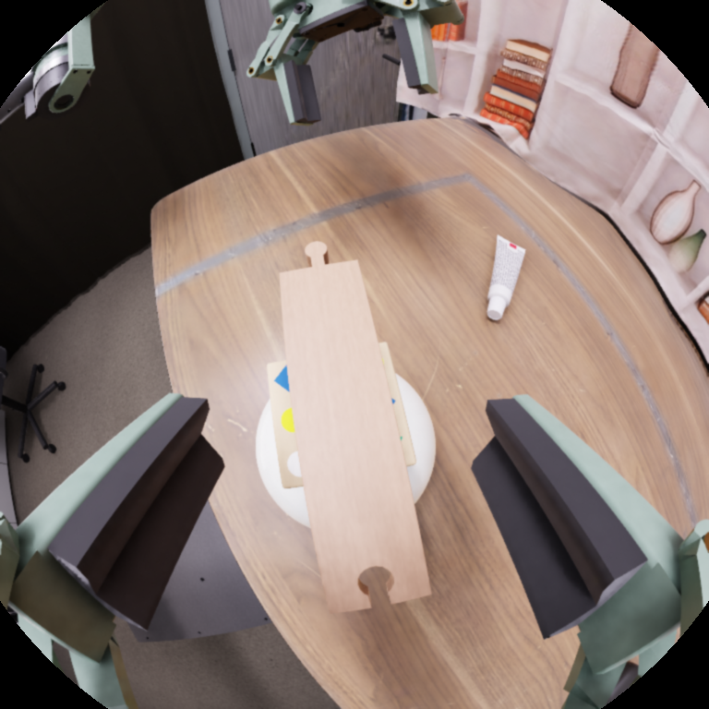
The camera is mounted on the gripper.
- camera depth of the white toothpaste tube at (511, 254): 12 in.
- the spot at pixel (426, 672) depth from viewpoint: 6 in.
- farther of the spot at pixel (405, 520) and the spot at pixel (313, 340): The spot at pixel (313, 340).
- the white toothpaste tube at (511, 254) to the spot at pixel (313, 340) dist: 11 in.
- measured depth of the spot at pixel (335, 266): 5 in.
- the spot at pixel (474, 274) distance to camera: 12 in.
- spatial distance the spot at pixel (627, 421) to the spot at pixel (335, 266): 14 in.
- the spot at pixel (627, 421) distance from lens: 9 in.
